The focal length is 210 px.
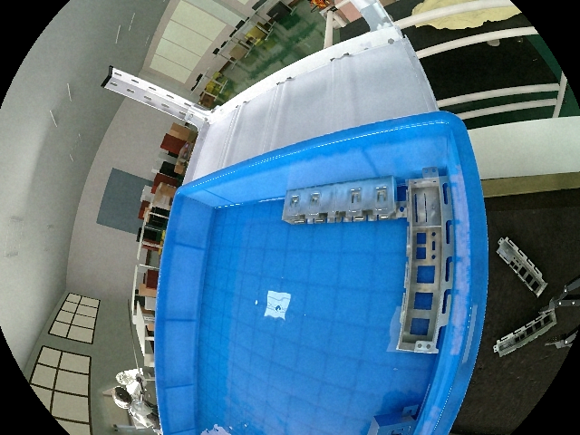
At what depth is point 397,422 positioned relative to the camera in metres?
0.090

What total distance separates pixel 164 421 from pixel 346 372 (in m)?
0.343

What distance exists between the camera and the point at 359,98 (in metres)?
0.228

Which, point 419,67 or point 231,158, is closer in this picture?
point 419,67

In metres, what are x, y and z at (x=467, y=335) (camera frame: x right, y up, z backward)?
(0.078, -0.052, -0.061)

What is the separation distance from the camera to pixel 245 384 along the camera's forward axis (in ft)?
0.676

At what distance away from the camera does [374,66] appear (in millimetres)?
225

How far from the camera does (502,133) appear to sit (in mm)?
288

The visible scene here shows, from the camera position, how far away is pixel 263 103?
0.358 m

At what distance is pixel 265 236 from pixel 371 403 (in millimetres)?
212

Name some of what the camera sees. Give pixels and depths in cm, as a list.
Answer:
- silver metal bracket [433,217]: 14.1 cm

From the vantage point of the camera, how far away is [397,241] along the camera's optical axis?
0.161m

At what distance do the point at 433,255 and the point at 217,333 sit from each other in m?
0.281

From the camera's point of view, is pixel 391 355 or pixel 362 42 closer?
pixel 391 355

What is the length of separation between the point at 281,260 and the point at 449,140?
0.629 ft

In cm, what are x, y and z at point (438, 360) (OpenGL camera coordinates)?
(11.2, -10.8, -10.8)

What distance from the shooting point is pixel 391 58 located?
0.211 metres

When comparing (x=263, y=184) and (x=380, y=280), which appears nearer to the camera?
(x=380, y=280)
